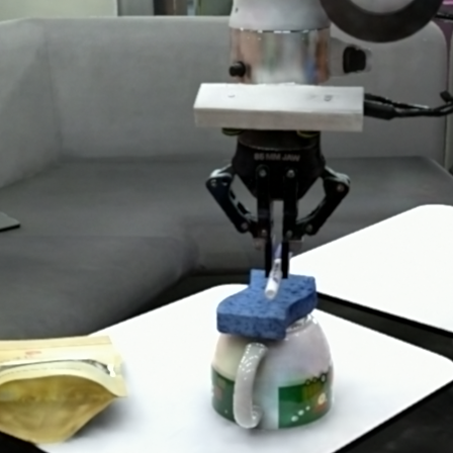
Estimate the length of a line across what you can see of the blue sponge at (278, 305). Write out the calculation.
True size ≈ 9.0 cm
Edges: (222, 299), (314, 309)
Size in pixels = sqrt((314 - 222)^2 + (309 - 299)^2) = 93 px
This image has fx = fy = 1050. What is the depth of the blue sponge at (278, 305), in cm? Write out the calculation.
Depth = focal length * true size / size in pixels = 1050 * 9.0 / 93 = 101.6 cm
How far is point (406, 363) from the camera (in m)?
1.10
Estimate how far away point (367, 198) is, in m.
2.26
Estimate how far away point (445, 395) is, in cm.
237.6
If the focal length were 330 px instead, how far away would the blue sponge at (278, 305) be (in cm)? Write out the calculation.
Depth = focal length * true size / size in pixels = 330 * 9.0 / 93 = 31.9 cm
